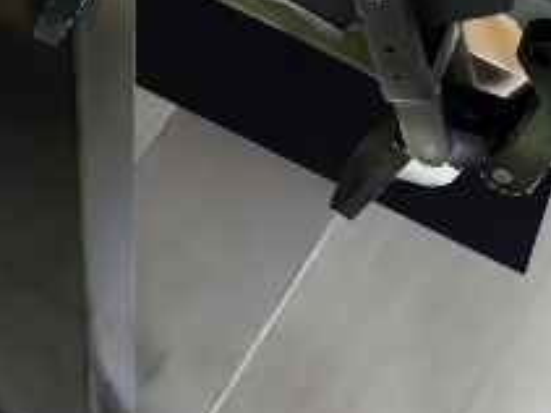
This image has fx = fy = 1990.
### nearer the camera? the point at [155, 265] or the point at [74, 377]
the point at [74, 377]

### nearer the camera? the point at [207, 132] or the point at [265, 6]
the point at [265, 6]

### Compute the depth of the point at [267, 16] in camera coordinates. Measure in centimeters.
about 87 centimetres

### What's the depth to the point at [144, 84]? Measure in centimeters.
about 167 centimetres

### How far is the point at [296, 249] from me, looking through this camera? Measure in centimeters.
about 161 centimetres

